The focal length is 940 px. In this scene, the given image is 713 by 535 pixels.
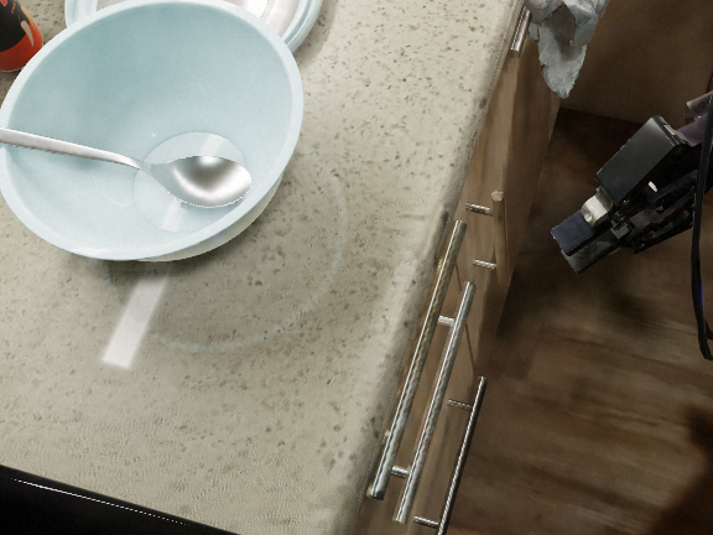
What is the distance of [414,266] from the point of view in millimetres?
593

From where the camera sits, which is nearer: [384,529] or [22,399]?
[22,399]

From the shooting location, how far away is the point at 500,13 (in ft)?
2.175

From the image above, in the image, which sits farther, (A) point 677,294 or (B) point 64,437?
(A) point 677,294

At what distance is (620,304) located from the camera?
145.2 cm

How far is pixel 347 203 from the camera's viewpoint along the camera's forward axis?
0.618 metres

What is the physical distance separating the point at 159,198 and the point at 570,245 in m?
0.275

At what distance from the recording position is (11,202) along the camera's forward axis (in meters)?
0.558

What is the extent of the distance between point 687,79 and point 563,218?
0.316 metres

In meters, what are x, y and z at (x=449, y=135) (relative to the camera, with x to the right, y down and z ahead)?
(0.063, -0.089, 0.627)

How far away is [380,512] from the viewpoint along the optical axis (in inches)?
32.62

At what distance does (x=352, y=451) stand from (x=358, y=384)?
40 millimetres

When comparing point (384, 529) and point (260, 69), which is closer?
point (260, 69)

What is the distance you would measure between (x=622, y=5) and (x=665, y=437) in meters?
0.630

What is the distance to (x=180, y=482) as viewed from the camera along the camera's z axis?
562mm

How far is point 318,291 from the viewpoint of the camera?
596 mm

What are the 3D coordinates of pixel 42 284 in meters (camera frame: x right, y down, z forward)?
(-0.199, 0.010, 0.628)

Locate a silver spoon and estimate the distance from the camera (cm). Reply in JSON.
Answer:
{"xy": [211, 190], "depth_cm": 62.9}
